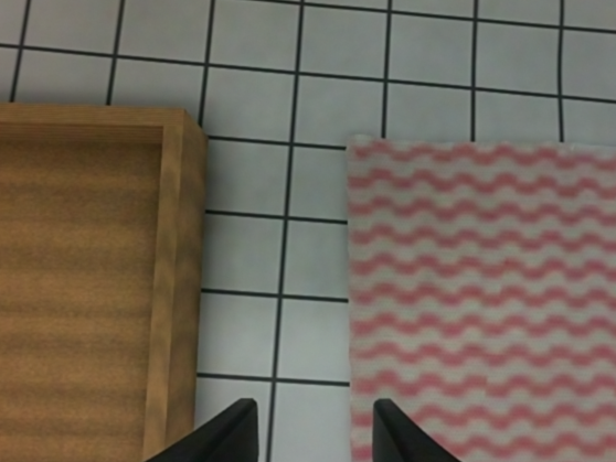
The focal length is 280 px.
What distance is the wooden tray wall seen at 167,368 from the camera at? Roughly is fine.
4 inches
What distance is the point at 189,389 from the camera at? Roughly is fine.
5 inches
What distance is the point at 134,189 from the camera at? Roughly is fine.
6 inches
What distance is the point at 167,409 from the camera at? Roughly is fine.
4 inches
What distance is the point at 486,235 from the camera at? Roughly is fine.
5 inches
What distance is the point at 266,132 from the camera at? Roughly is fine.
6 inches
